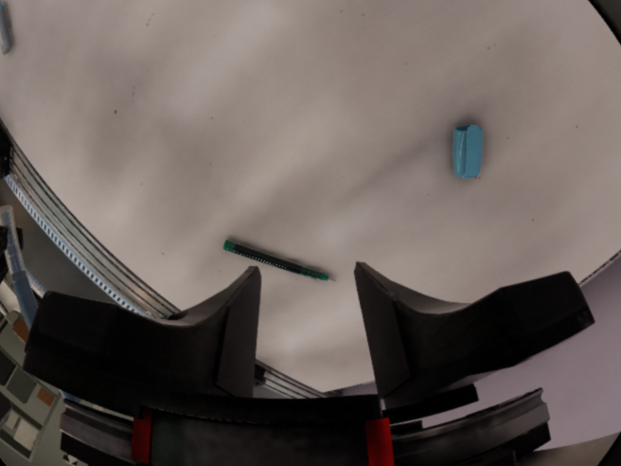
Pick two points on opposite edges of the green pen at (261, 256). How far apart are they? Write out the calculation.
Actual size ≈ 11.7 cm
Edge pixels: (224, 244), (330, 280)
Size in pixels = √((330 - 224)² + (280 - 244)²) = 112 px
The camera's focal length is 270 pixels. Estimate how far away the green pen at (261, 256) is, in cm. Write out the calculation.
Distance = focal length × actual size / size in pixels = 270 × 11.7 / 112 = 28.2 cm
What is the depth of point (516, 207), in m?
0.220
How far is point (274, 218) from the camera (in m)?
0.256
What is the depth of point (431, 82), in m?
0.173
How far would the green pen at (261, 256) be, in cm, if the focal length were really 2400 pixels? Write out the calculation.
Distance = focal length × actual size / size in pixels = 2400 × 11.7 / 112 = 250.7 cm
